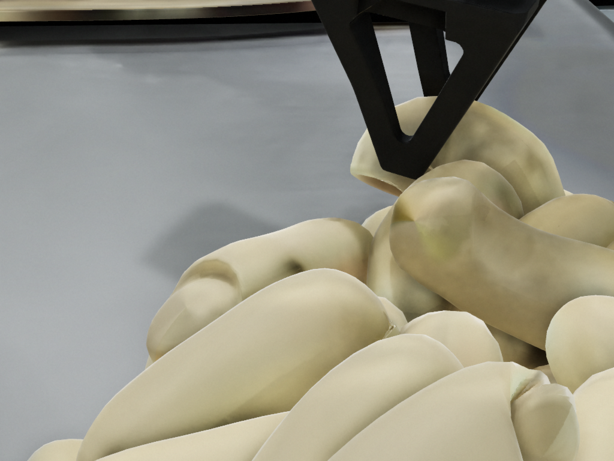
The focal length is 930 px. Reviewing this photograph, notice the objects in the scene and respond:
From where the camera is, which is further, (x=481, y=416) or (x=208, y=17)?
(x=208, y=17)

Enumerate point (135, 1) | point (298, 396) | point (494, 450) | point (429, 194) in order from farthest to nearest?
point (135, 1) → point (429, 194) → point (298, 396) → point (494, 450)

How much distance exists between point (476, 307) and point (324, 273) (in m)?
0.055

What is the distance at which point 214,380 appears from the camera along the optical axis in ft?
0.652

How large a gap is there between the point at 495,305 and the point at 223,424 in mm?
86

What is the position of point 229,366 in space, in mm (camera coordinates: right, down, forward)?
(-17, 29, 200)

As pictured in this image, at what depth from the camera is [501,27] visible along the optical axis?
0.844 ft

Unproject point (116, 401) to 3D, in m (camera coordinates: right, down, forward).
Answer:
(-0.041, 0.037, 0.202)

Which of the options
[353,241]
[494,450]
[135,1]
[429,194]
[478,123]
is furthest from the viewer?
[135,1]

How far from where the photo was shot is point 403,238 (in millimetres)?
245

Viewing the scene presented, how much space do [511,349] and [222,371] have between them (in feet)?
0.302

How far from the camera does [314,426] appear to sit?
16.0cm

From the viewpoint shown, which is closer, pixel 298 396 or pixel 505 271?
pixel 298 396

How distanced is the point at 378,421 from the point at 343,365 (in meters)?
0.024

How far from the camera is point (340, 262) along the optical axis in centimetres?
25.6

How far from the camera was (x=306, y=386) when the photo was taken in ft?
0.670

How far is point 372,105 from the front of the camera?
305mm

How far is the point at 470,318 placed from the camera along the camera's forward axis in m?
0.220

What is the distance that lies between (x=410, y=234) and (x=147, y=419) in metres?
0.086

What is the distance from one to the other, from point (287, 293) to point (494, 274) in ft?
0.208

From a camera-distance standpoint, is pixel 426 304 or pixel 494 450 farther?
pixel 426 304

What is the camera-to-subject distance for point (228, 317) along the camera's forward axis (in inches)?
8.26

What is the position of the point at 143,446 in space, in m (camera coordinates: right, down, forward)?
(-0.032, 0.043, 0.184)
